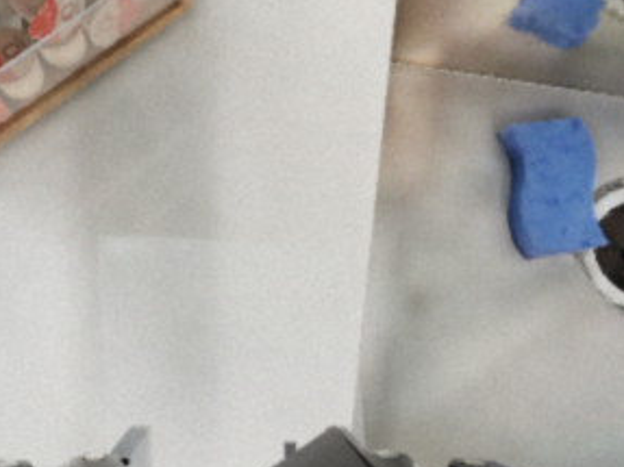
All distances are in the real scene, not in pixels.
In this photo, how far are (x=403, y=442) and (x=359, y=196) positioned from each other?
0.236 metres

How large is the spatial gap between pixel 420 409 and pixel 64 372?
300 mm

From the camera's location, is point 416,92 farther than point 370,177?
Yes

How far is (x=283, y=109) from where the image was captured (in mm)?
360

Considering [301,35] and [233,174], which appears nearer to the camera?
[233,174]

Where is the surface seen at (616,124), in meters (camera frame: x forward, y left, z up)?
(0.579, -0.268, 0.095)

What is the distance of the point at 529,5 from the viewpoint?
18.50 inches

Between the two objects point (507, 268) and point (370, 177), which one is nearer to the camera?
point (370, 177)

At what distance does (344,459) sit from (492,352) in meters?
0.491

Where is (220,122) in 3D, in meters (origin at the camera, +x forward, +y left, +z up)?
(0.352, 0.057, 0.066)

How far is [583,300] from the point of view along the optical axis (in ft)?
1.775

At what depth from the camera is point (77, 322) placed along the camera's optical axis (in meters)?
0.312

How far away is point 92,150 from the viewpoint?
0.337m

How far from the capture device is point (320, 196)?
0.350m

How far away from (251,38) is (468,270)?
0.280 m

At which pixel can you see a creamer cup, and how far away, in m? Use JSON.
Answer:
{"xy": [55, 9], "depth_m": 0.295}

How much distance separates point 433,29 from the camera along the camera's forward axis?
1.659 ft

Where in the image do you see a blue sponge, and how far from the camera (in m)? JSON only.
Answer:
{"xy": [544, 216], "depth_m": 0.527}

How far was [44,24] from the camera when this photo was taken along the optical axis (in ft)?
0.966
